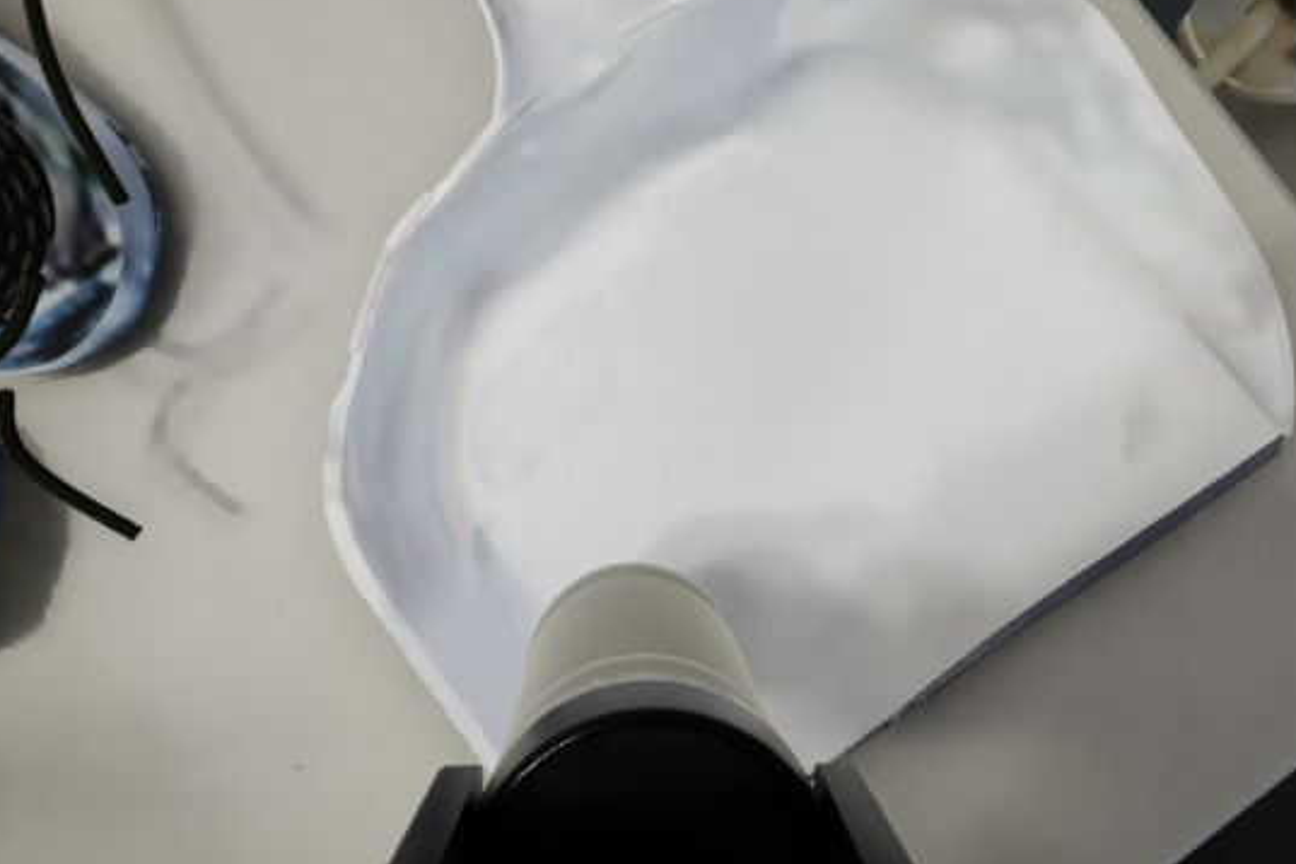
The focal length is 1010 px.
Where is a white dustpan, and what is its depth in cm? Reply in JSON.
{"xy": [771, 240], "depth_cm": 30.2}
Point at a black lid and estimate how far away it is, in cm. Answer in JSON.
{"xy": [628, 792], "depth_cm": 12.9}
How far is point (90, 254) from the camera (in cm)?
26.7
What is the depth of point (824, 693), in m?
0.287
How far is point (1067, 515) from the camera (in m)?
0.293
